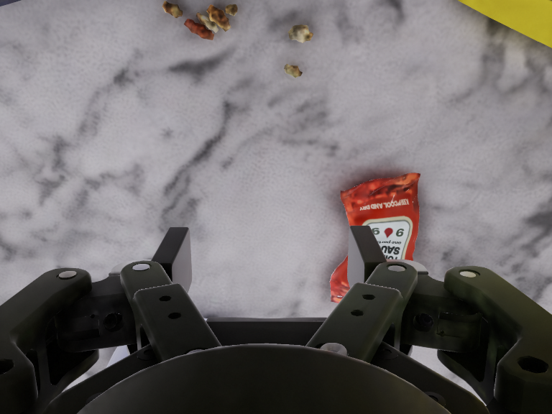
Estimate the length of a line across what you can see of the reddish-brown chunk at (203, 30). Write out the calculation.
Actual span ≈ 1.2 cm
Opposite edges: (184, 22), (214, 36)
Span in pixels = sqrt((214 - 184)^2 + (36 - 22)^2) = 33 px
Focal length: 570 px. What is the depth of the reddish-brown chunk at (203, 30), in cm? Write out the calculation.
Depth = focal length * actual span / span in pixels = 570 * 1.2 / 33 = 20.7 cm
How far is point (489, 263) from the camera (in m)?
0.272
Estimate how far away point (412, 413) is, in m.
0.069
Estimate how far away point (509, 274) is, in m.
0.275
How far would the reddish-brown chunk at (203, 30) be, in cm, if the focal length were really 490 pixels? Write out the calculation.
Depth = focal length * actual span / span in pixels = 490 * 1.2 / 33 = 17.8 cm
